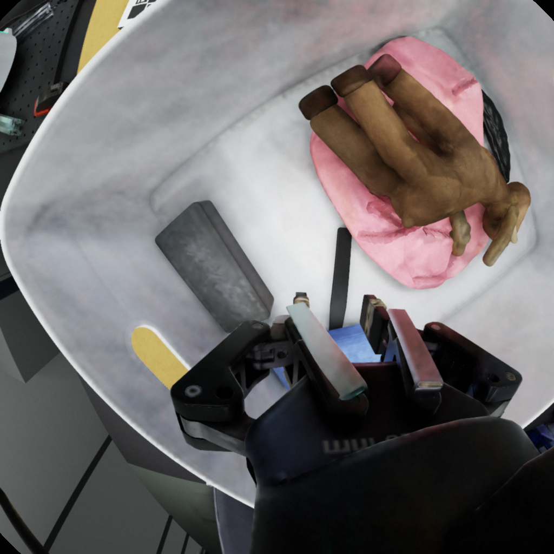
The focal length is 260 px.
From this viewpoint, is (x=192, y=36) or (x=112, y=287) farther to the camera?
(x=112, y=287)

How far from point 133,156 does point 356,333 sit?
0.745ft

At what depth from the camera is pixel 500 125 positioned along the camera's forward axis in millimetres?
158

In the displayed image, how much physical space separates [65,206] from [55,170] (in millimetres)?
38

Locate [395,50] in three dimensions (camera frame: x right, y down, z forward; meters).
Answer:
(0.101, -0.194, 0.145)

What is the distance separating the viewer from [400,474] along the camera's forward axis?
0.091 ft

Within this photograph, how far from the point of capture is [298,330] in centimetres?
10.2

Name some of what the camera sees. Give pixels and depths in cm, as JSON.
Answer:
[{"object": "black pouch", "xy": [500, 152], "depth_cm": 16.8}, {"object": "brown plush toy", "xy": [446, 145], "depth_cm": 13.9}, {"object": "black utensil", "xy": [342, 233], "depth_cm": 21.7}, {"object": "dark grey board eraser", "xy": [219, 263], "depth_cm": 20.3}]

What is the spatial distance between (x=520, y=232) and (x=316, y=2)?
30.1cm

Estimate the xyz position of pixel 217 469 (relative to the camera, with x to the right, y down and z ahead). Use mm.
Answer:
(-38, 121, 129)

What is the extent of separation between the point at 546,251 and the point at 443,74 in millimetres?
224

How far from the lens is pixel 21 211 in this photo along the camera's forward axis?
0.274 feet

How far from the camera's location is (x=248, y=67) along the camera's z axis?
118 millimetres

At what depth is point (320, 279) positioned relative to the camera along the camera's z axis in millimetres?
237

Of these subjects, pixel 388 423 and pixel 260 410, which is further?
pixel 260 410

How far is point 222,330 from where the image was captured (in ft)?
0.735

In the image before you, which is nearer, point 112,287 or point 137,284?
point 112,287

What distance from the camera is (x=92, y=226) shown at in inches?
5.67
